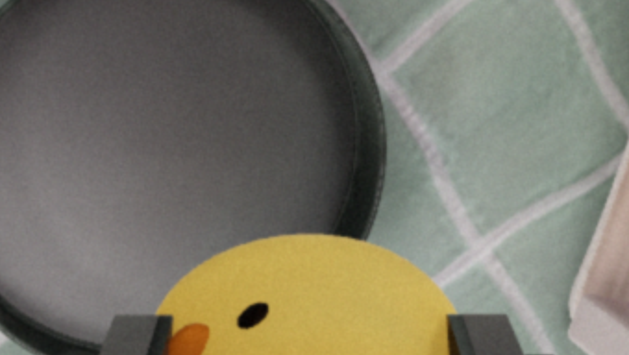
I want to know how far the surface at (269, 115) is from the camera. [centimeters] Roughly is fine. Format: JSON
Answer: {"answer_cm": 25}
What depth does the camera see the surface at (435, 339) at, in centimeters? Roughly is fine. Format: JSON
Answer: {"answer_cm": 15}
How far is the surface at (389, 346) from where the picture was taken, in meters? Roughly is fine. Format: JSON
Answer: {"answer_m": 0.14}
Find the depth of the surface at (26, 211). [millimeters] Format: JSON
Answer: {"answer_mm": 244}
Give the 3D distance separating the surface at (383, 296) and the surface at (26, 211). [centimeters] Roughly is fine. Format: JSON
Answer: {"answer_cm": 11}
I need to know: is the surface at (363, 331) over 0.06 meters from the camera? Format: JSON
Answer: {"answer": true}
